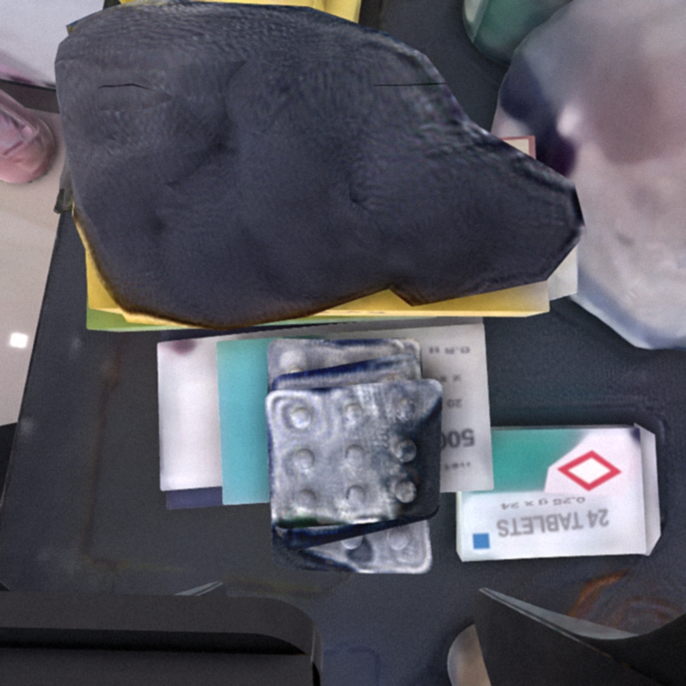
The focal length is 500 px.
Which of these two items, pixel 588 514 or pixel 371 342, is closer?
pixel 371 342

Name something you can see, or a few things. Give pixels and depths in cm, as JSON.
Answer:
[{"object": "box", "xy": [540, 515], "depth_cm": 27.7}, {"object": "bent blister pack", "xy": [333, 458], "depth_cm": 18.6}, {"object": "dark cloth", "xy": [206, 139], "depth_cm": 14.9}]

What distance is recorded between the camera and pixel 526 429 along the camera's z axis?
28.0cm

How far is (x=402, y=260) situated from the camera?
139 millimetres

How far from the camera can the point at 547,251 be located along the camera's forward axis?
0.427 feet

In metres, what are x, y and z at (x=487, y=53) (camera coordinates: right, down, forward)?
(0.084, -0.170, 0.290)

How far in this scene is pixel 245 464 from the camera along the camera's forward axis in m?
0.204

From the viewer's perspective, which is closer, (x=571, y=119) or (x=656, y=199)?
(x=656, y=199)

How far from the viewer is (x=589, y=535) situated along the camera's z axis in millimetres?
277

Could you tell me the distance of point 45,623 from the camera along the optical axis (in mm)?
36

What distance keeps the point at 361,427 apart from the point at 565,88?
0.191 meters

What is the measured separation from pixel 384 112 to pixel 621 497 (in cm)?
25.4

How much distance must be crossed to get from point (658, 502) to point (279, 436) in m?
0.229

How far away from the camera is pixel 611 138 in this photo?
21.3 cm

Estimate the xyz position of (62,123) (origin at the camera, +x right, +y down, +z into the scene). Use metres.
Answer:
(-0.086, -0.067, 0.151)

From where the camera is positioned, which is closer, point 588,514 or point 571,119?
point 571,119

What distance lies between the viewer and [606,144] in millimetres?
218

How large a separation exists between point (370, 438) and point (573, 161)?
0.543ft
